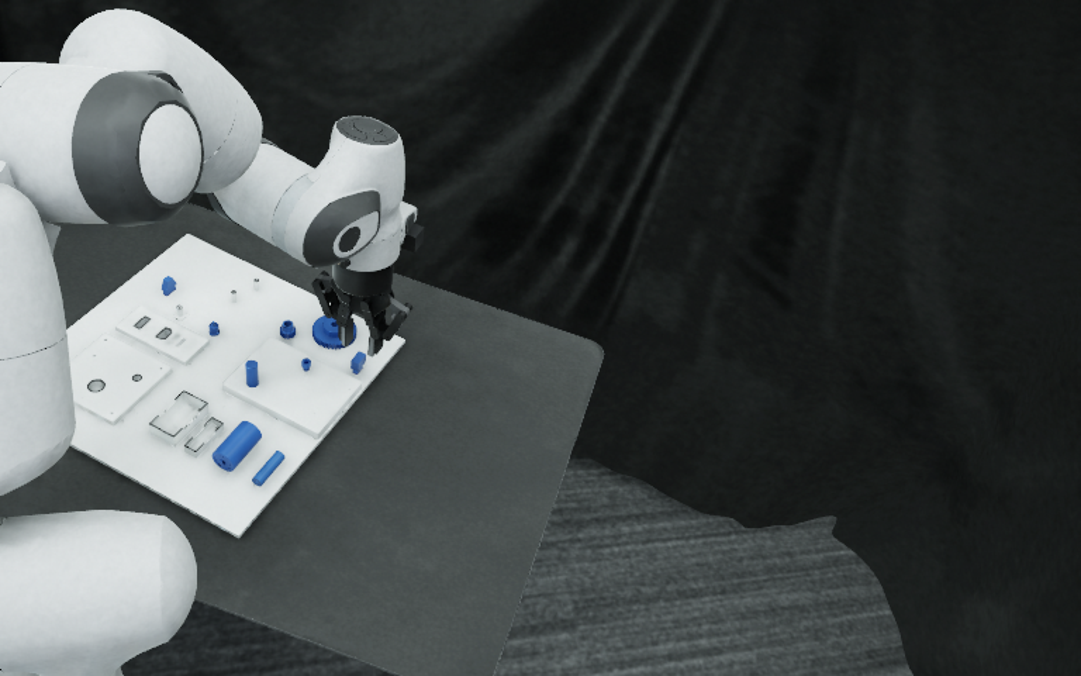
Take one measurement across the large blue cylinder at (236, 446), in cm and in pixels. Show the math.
True size ~ 6.6 cm
Edges: (219, 466), (255, 425)
Size in pixels = sqrt((255 - 219)**2 + (466 - 425)**2) = 55 px
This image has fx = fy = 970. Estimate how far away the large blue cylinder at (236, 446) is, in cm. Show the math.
Distance from the camera = focal length * true size / size in pixels = 970 * 6.6 / 55 = 116.4 cm
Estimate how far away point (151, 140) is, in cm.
63.6
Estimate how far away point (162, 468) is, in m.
1.194
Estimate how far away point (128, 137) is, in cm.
62.5
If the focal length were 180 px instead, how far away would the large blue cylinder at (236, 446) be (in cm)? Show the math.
Distance from the camera = focal length * true size / size in pixels = 180 * 6.6 / 55 = 21.6 cm
